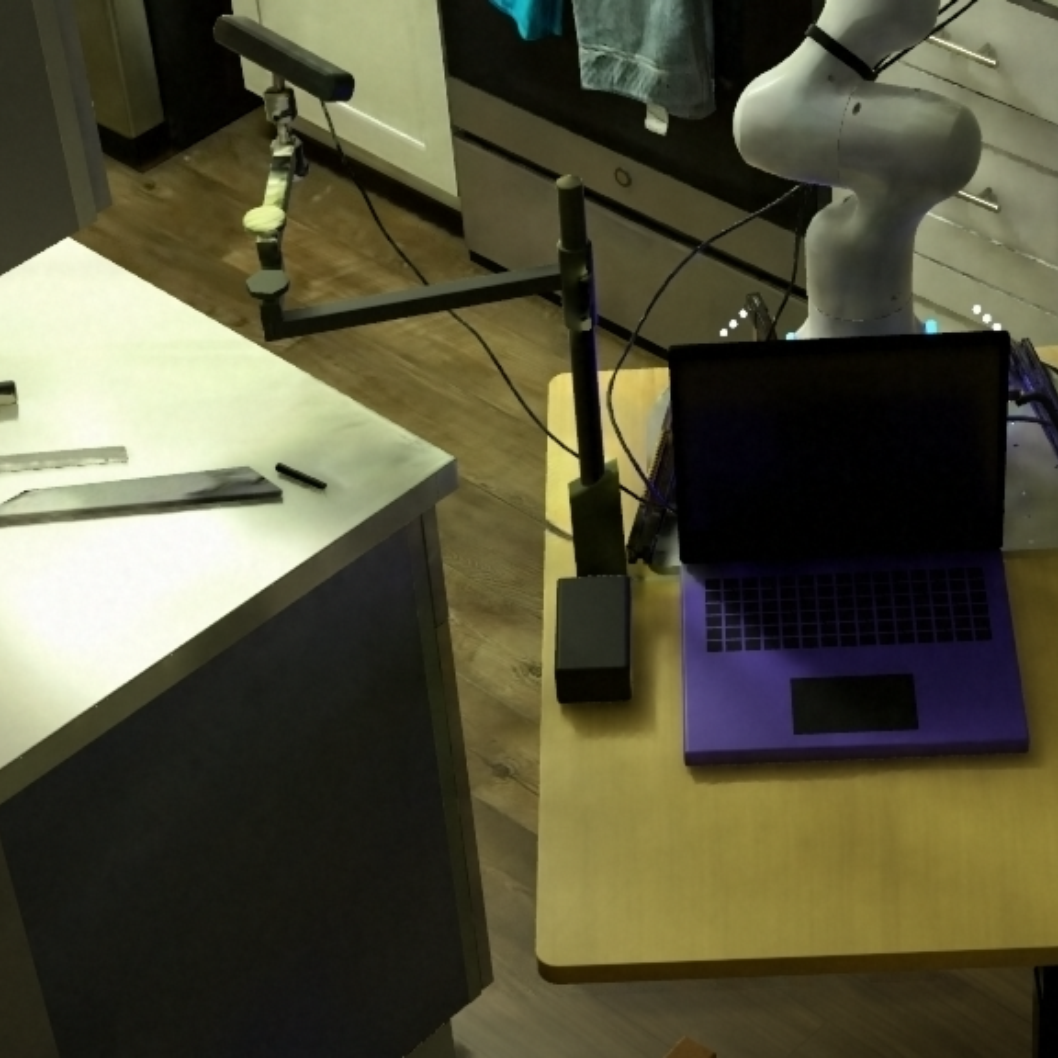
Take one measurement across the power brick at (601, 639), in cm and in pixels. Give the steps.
Physical size: about 7.6 cm
Endpoints: (554, 639), (631, 639)
Apparent size = 631 - 554 = 77 px
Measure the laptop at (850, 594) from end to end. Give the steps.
Physical size: about 40.8 cm
Endpoints: (840, 338), (857, 760)
Apparent size = sqrt((857 - 840)^2 + (760 - 338)^2) = 422 px
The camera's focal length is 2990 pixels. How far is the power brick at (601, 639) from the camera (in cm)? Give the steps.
Depth = focal length * physical size / apparent size = 2990 * 7.6 / 77 = 295.1 cm
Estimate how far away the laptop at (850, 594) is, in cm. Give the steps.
Depth = focal length * physical size / apparent size = 2990 * 40.8 / 422 = 289.1 cm
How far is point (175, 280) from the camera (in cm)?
490.3
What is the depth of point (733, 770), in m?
2.883
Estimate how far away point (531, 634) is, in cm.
416.7
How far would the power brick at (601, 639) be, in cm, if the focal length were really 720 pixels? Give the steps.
Depth = focal length * physical size / apparent size = 720 * 7.6 / 77 = 71.1 cm
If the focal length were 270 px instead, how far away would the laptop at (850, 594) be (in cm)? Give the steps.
Depth = focal length * physical size / apparent size = 270 * 40.8 / 422 = 26.1 cm
